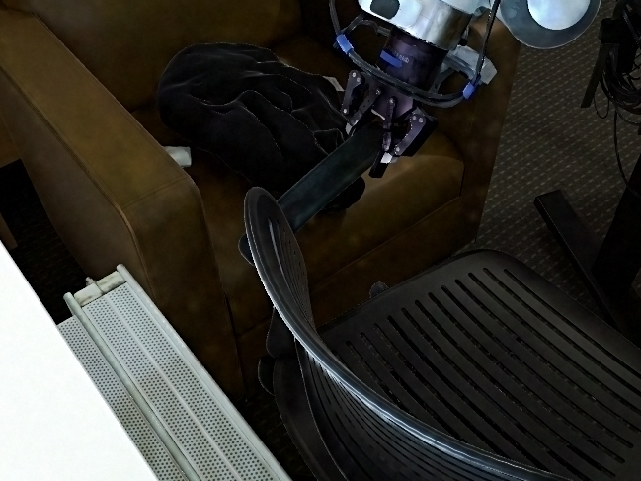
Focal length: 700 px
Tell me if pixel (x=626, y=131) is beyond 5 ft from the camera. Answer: Yep
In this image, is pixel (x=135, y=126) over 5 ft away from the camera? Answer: Nope
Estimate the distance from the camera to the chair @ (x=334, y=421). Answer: 2.7 ft
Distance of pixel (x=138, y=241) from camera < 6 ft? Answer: Yep
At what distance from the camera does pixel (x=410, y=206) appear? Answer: 4.5 ft
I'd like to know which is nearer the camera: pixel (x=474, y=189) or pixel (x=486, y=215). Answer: Pixel (x=474, y=189)
